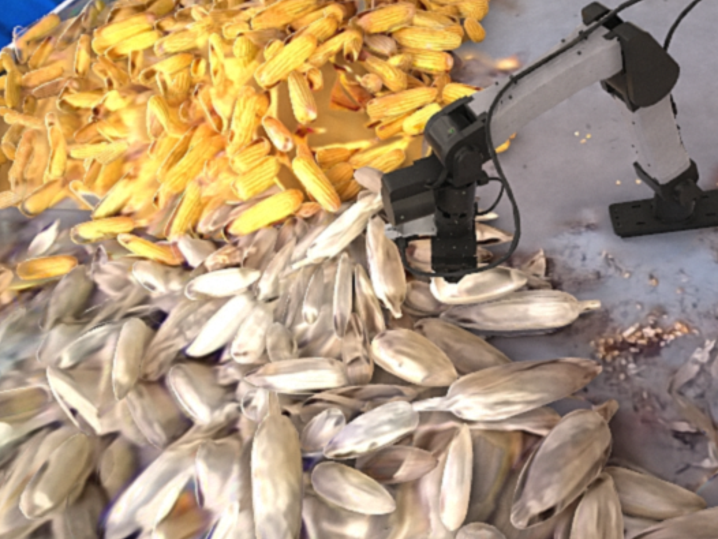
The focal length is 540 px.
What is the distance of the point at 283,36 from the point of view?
145.7 cm

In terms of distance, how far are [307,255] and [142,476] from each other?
0.50 m

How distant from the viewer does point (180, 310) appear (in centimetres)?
117.9

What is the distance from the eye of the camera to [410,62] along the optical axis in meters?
1.38

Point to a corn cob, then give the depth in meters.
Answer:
(321, 194), 1.200 meters

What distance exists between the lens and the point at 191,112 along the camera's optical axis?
4.660 ft

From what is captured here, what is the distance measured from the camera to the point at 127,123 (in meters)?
1.55

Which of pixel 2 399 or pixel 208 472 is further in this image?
pixel 2 399

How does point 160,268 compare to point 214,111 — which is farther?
point 214,111

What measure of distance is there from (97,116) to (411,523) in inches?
56.79

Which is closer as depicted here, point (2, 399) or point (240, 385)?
point (240, 385)

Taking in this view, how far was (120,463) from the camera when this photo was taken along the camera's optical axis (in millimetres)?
1036

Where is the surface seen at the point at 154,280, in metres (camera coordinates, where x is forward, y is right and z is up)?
(1.246, -0.464, -0.023)

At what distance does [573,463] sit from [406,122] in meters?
0.86

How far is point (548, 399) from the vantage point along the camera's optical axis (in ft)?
2.67

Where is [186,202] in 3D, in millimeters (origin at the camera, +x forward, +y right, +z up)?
(1326, -421, 166)

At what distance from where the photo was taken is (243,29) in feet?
4.76

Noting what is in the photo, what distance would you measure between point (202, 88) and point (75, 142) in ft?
1.64
